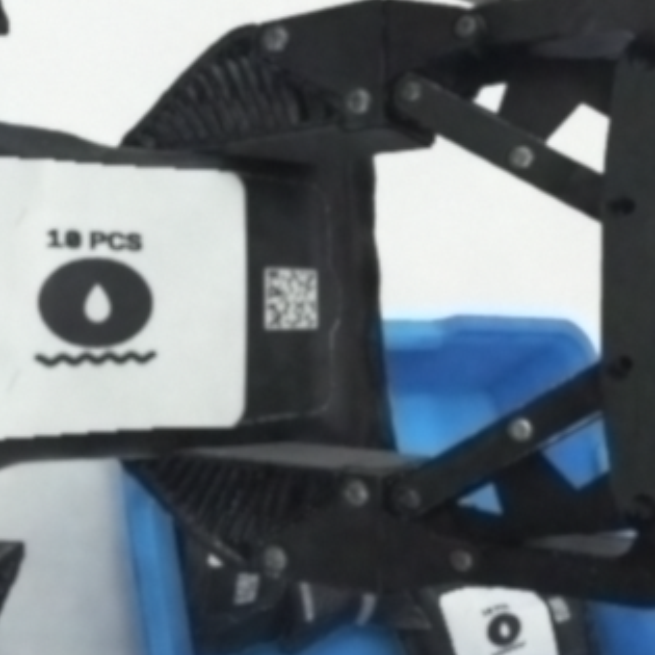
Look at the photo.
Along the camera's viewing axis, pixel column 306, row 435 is 0.197 metres out.
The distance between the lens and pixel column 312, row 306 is 0.191 metres.
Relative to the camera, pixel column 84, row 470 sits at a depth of 0.404 metres.
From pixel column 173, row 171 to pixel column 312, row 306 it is 0.043 metres.
